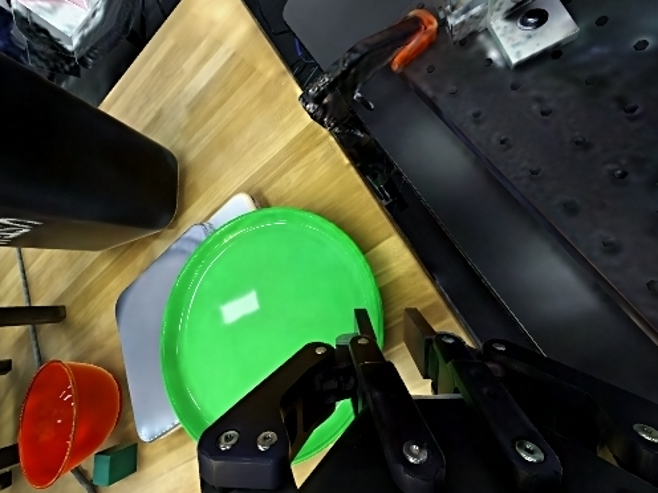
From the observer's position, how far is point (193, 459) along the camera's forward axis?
25.1 cm

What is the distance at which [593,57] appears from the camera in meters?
0.152

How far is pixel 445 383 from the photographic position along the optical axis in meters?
0.104

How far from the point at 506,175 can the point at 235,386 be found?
225mm

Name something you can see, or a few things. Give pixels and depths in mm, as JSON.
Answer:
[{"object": "dark wooden furniture", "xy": [25, 312], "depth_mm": 363}, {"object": "red bowl", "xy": [55, 400], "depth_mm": 318}, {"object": "green block", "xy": [120, 464], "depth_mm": 269}]

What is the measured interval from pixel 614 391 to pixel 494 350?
3.4 cm

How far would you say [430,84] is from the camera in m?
0.193

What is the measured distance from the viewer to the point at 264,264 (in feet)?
0.719

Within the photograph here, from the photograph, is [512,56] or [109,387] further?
[109,387]

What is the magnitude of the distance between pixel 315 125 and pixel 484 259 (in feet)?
0.589

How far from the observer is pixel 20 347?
445 mm

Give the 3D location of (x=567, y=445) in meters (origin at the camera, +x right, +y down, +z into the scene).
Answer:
(0.061, 0.051, 0.071)

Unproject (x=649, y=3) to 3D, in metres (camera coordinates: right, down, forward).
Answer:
(0.171, -0.130, 0.145)

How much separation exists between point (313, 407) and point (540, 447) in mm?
75

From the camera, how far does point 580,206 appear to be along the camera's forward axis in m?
0.145

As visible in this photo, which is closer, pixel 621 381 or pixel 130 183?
pixel 621 381

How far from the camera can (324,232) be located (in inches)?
8.28

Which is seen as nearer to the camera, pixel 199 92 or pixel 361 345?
pixel 361 345
